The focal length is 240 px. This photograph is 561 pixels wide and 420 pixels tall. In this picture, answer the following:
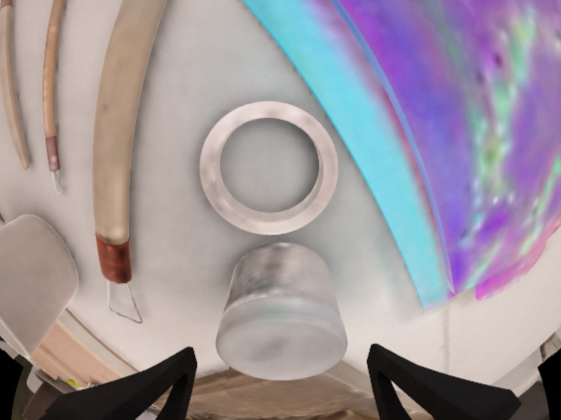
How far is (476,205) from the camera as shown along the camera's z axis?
0.107m

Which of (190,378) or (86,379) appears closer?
(190,378)

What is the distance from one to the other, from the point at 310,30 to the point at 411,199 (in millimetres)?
100

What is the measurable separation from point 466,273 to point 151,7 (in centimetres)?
24.0

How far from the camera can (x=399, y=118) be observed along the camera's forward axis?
0.324 ft

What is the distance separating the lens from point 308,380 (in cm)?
16.0

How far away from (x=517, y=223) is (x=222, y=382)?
0.280m

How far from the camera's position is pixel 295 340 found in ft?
0.293

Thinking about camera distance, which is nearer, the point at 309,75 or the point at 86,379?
the point at 309,75

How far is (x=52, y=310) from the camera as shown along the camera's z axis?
0.107 metres

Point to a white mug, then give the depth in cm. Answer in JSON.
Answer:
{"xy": [30, 303], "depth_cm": 8.7}

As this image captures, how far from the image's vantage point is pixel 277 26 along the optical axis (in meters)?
0.083

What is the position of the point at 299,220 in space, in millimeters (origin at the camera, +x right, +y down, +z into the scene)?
(9, 5, 114)

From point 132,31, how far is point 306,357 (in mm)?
166

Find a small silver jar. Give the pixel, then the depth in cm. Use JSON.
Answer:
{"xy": [268, 262], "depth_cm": 11.4}

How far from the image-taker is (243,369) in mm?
102

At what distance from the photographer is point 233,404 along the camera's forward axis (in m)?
0.191

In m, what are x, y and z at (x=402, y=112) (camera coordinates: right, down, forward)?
(0.055, -0.043, 0.092)

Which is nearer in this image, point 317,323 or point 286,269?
point 317,323
